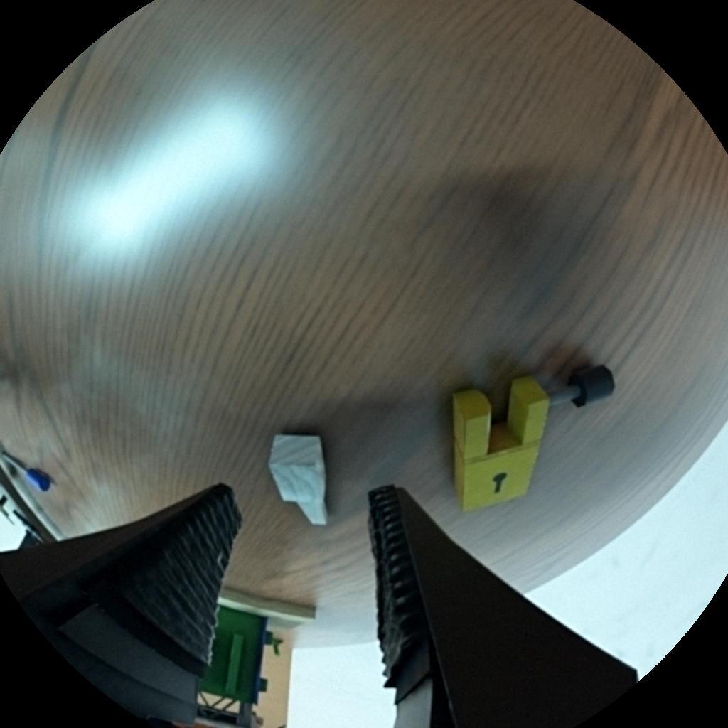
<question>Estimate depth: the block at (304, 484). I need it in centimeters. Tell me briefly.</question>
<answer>The camera is 9.4 cm from the block at (304, 484).</answer>
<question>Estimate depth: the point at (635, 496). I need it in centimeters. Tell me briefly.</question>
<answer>The camera is 16.0 cm from the point at (635, 496).</answer>
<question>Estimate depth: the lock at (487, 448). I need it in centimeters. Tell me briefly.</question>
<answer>The camera is 9.2 cm from the lock at (487, 448).</answer>
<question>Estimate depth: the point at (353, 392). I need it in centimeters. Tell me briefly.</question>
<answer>The camera is 9.3 cm from the point at (353, 392).</answer>
